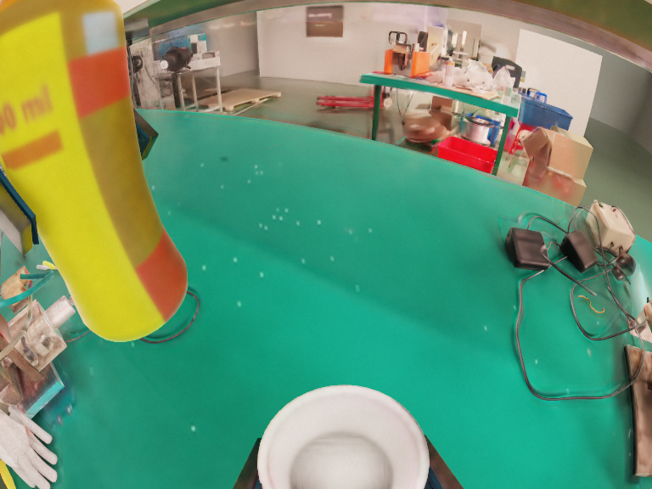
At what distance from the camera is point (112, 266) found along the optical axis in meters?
0.109

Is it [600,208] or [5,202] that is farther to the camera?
[600,208]

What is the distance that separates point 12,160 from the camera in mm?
64

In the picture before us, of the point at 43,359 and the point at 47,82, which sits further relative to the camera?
the point at 43,359

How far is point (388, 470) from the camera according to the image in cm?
13.0

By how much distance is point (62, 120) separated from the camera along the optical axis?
0.226 ft

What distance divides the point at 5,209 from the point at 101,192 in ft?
0.132

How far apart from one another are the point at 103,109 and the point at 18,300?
0.298 m

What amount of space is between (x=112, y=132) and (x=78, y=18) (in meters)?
0.046

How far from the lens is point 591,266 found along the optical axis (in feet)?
1.573

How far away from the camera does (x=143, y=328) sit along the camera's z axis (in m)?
0.128

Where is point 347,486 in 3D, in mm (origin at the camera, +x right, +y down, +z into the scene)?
(11, 126, 125)

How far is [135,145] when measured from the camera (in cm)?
10.8

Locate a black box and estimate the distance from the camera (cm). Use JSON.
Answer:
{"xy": [528, 240], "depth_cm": 51.3}

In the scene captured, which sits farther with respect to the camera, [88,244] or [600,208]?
[600,208]

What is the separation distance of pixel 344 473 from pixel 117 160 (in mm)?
181

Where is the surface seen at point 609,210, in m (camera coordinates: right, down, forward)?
(0.743, -0.090, 0.559)

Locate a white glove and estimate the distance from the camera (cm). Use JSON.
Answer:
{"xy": [30, 426], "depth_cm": 21.3}

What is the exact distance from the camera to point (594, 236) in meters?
0.570
